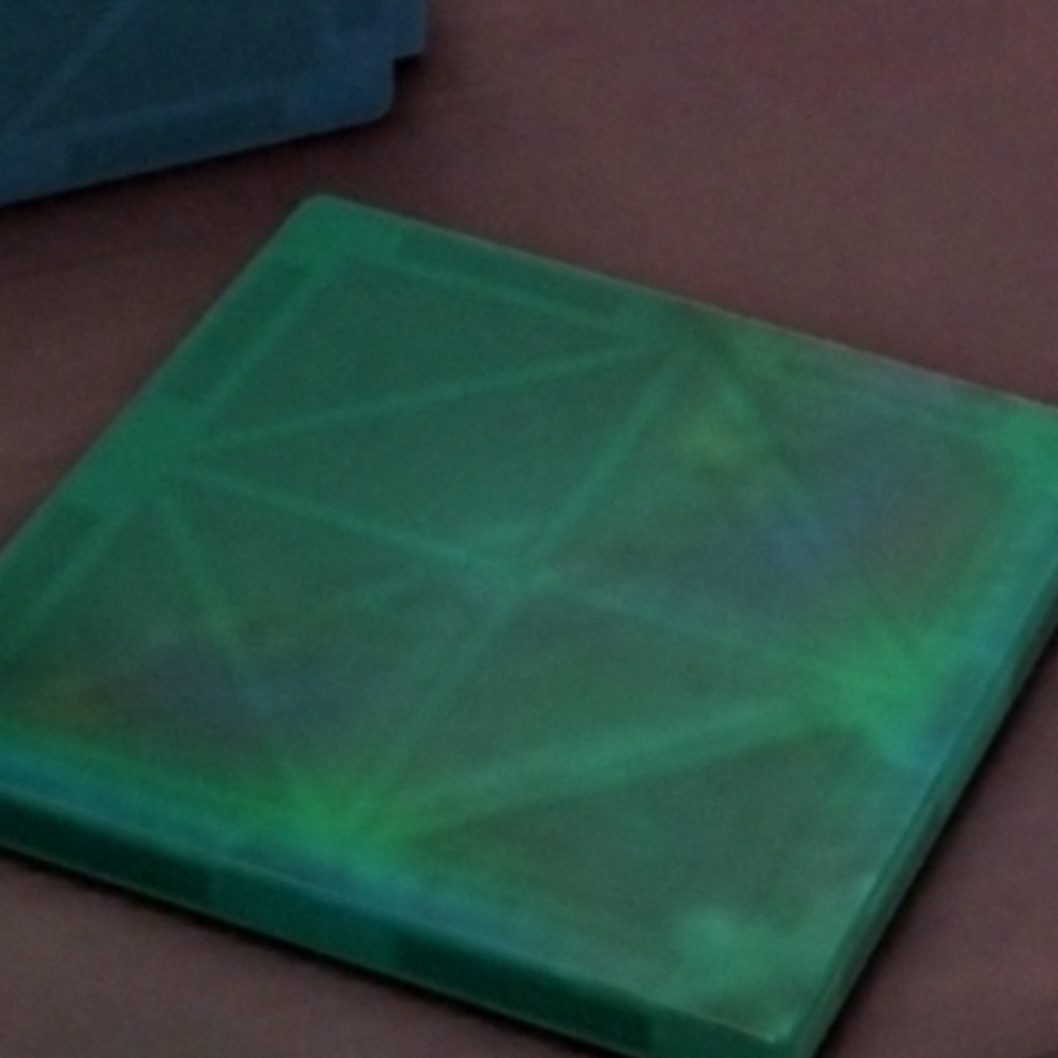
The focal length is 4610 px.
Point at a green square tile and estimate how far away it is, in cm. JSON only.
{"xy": [419, 521], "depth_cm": 35.7}
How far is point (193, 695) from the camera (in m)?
0.340
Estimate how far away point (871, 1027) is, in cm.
32.9
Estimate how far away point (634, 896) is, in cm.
32.8
